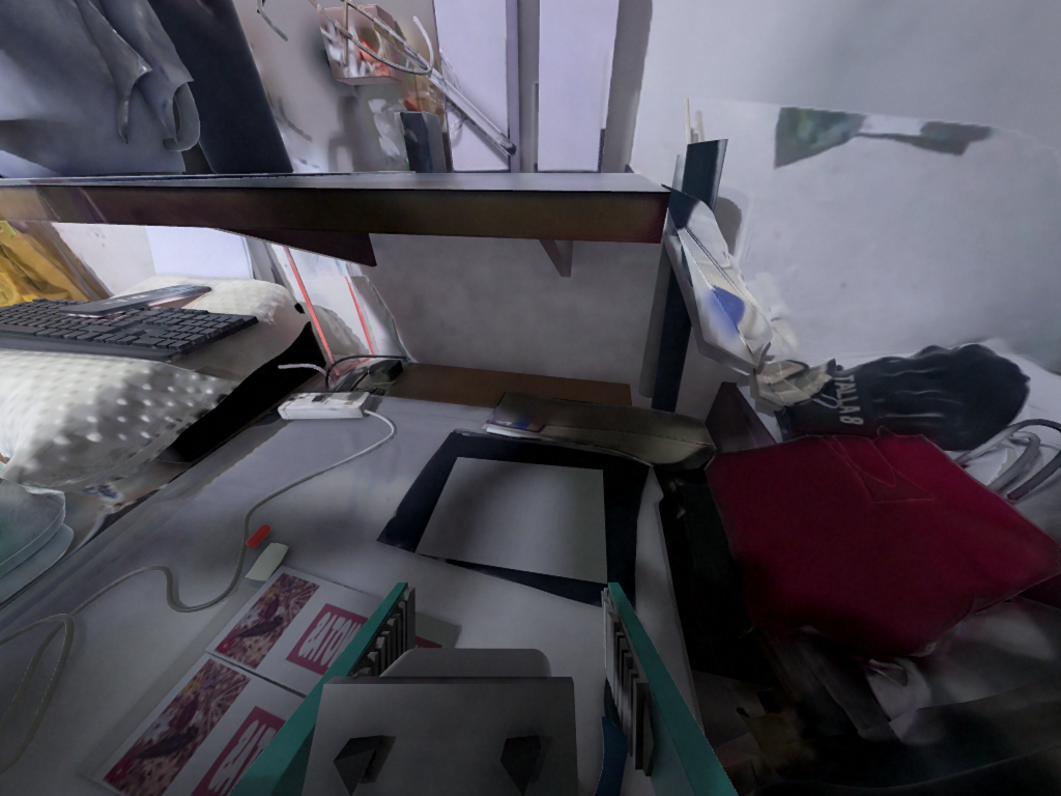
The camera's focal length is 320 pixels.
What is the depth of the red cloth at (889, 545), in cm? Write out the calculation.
Actual size ~ 19.1 cm
Opposite edges: (869, 440), (910, 655)
Apparent size = sqrt((910 - 869)**2 + (655 - 440)**2) = 219 px
Distance = focal length * actual size / apparent size = 320 * 19.1 / 219 = 27.9 cm
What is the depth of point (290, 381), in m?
0.60
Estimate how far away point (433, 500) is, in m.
0.41
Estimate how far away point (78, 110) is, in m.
0.18
